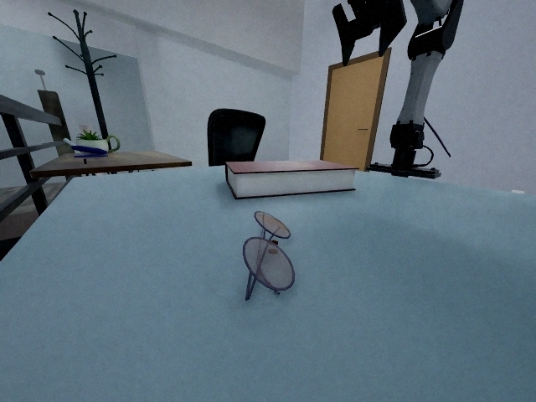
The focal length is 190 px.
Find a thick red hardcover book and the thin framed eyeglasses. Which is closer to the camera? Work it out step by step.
Thick red hardcover book: pixel (293, 173), depth ~ 38.1 cm
Thin framed eyeglasses: pixel (275, 270), depth ~ 14.6 cm
Comparison: 14.6 < 38.1
Closer: thin framed eyeglasses
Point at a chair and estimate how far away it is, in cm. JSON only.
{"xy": [247, 130], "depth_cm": 134.6}
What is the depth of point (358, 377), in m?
0.09
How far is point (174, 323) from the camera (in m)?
0.12
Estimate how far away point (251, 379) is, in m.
0.09
